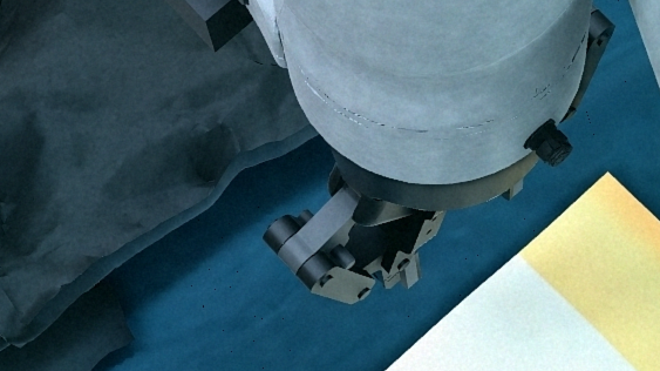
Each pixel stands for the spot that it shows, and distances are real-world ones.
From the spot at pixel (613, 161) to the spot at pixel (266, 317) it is 154 millimeters.
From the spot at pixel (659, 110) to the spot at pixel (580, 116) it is 32 millimeters.
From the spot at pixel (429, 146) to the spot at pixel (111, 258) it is 272 millimeters.
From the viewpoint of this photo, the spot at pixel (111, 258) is 842 millimeters away.
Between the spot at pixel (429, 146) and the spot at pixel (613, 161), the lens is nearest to the spot at pixel (429, 146).
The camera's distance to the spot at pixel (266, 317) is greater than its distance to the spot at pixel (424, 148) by 277 millimeters.
